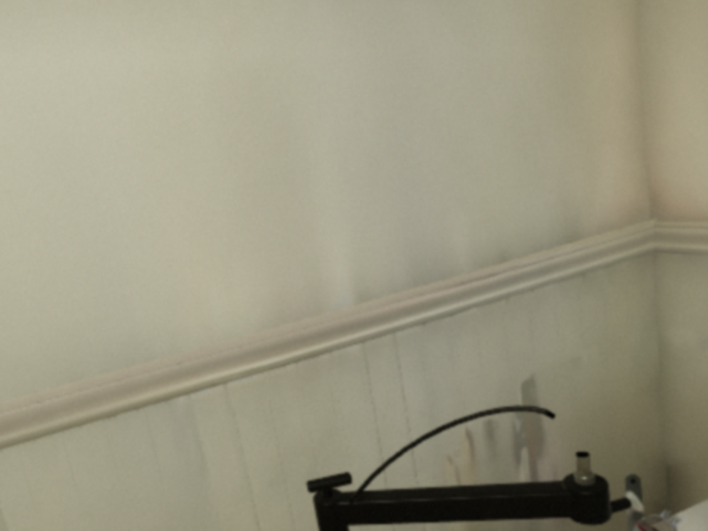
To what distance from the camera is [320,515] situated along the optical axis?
21.72 inches

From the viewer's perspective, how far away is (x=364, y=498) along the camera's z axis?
55.3 cm

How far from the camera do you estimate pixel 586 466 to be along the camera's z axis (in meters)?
0.53

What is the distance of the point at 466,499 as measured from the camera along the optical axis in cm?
53.8

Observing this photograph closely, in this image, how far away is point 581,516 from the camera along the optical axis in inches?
20.75

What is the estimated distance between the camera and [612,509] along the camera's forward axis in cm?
54.6
